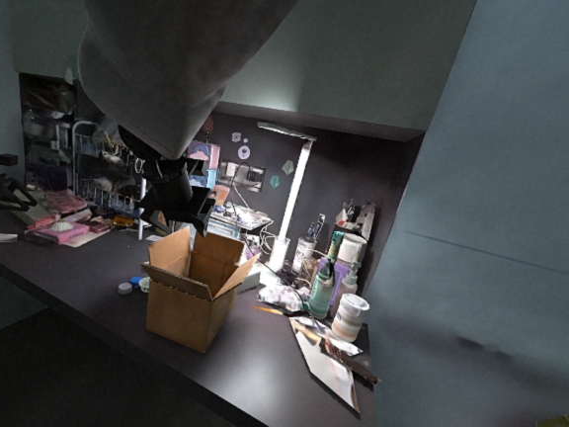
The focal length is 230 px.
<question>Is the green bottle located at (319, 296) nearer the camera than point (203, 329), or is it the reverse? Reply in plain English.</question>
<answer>In the comparison between the green bottle located at (319, 296) and point (203, 329), the closer to the camera is point (203, 329).</answer>
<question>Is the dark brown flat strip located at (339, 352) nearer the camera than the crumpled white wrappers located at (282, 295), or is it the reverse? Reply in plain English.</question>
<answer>In the comparison between the dark brown flat strip located at (339, 352) and the crumpled white wrappers located at (282, 295), the closer to the camera is the dark brown flat strip.</answer>
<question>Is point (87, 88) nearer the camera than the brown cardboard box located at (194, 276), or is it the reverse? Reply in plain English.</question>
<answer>In the comparison between point (87, 88) and the brown cardboard box located at (194, 276), the closer to the camera is point (87, 88).</answer>
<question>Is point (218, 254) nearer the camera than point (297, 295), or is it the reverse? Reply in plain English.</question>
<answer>In the comparison between point (218, 254) and point (297, 295), the closer to the camera is point (218, 254).</answer>
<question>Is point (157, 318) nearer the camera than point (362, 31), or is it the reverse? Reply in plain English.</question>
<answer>In the comparison between point (157, 318) and point (362, 31), the closer to the camera is point (157, 318).</answer>
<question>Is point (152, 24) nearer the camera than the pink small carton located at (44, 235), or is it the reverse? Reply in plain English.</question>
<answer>In the comparison between point (152, 24) and the pink small carton located at (44, 235), the closer to the camera is point (152, 24).</answer>
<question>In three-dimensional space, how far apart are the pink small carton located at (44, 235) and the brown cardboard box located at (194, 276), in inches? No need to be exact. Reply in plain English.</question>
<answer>Going straight from the pink small carton located at (44, 235) to the brown cardboard box located at (194, 276) covers 19 in.</answer>
